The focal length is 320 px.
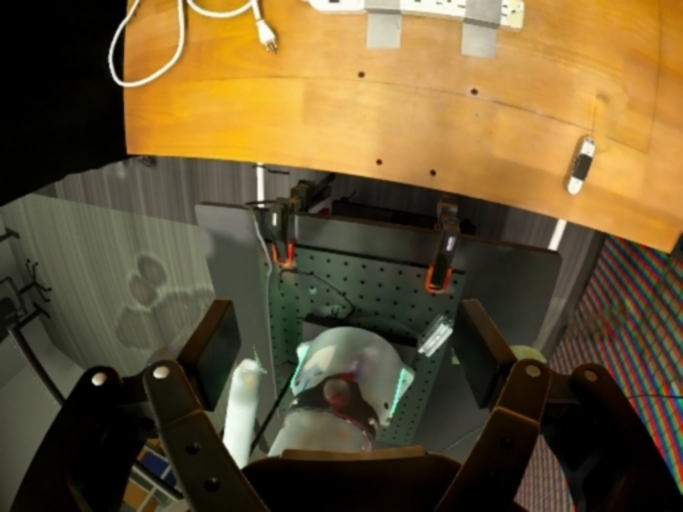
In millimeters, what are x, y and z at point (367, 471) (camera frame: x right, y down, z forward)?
(5, 41, 51)

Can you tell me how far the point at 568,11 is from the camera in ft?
0.88

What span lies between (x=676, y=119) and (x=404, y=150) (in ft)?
1.53

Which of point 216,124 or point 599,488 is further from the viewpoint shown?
point 216,124

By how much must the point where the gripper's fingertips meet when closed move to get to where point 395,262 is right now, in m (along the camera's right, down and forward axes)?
(0.071, -0.012, 0.299)

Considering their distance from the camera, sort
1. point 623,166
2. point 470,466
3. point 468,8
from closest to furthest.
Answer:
point 470,466
point 468,8
point 623,166

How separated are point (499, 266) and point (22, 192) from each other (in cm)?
80.0

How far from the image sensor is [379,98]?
1.345 ft

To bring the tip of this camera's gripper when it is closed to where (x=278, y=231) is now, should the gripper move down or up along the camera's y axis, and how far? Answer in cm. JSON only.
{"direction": "up", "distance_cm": 5.3}

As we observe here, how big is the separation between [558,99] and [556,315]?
4.078 feet

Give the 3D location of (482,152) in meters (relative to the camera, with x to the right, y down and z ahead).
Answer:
(0.197, -0.145, 0.403)

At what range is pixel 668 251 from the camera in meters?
0.35

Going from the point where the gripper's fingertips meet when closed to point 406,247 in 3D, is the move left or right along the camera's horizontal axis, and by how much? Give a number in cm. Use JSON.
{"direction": "right", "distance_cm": 8.5}

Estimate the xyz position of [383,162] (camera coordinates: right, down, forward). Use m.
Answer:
(0.061, -0.137, 0.451)

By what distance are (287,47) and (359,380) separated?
1.582 feet

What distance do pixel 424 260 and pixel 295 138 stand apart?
0.881 feet

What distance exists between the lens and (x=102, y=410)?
0.06 m

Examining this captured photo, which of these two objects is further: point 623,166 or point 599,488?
point 623,166

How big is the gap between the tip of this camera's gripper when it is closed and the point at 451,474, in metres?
0.09

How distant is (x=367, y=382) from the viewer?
38.2 centimetres

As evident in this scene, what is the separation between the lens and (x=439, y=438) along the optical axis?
58.7 centimetres

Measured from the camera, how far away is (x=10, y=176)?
1.089 ft

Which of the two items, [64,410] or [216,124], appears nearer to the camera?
[64,410]

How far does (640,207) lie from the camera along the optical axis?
0.35m

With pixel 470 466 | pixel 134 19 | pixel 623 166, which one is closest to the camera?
pixel 470 466

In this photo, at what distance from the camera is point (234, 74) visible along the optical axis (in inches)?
17.55

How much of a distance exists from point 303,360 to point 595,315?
1.07 meters
